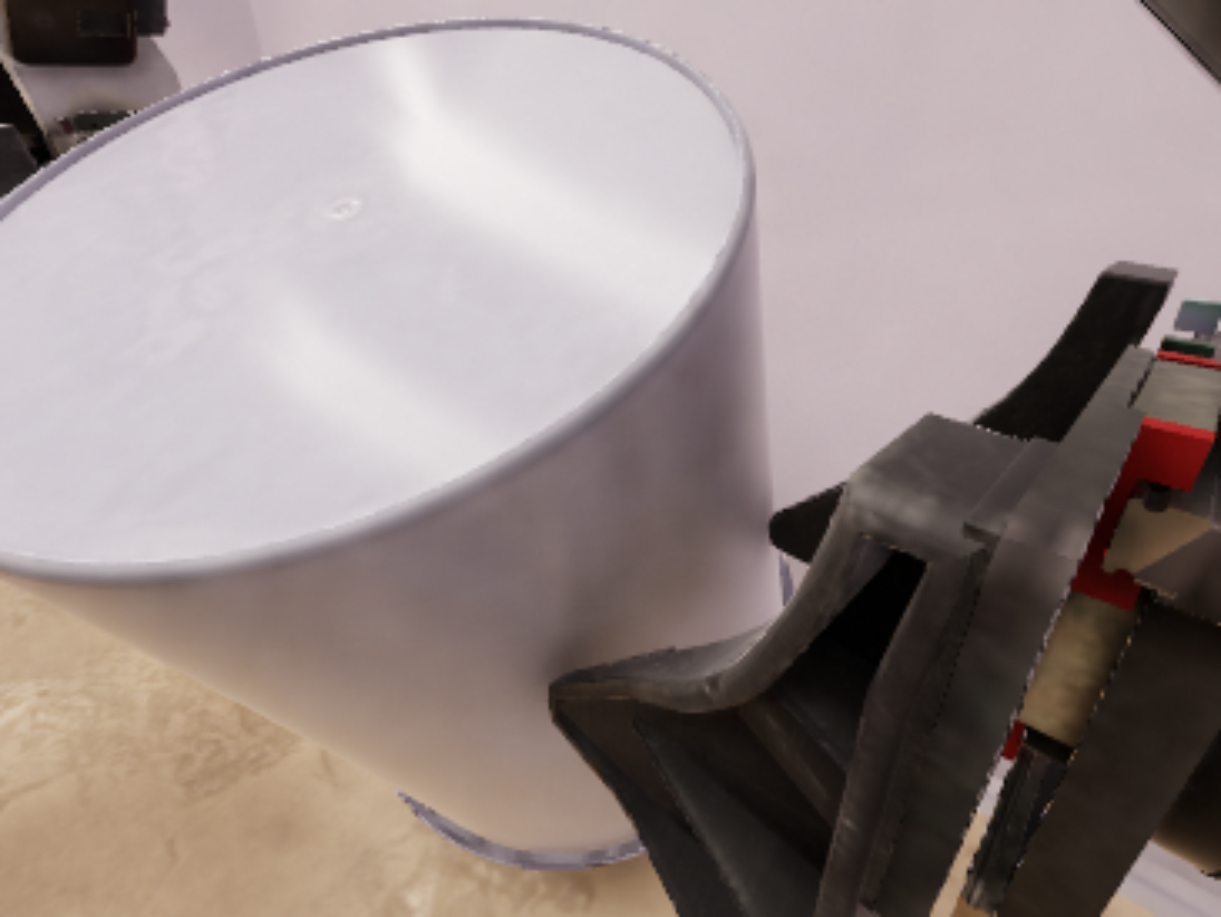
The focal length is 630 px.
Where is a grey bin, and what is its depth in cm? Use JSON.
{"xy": [329, 389], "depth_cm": 11.3}
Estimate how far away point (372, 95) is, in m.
0.182
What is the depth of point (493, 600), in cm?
11.6
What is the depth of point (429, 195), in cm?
14.8
